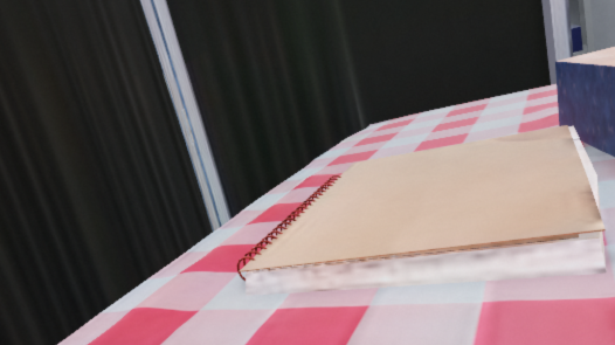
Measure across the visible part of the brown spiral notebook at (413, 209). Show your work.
Physical span ≈ 15.6 cm
Edges: (286, 218), (599, 198)
Span in pixels = √((599 − 286)² + (218 − 198)²) = 314 px
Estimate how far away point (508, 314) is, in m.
0.172
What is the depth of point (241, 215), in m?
0.403
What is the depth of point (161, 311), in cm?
25.6
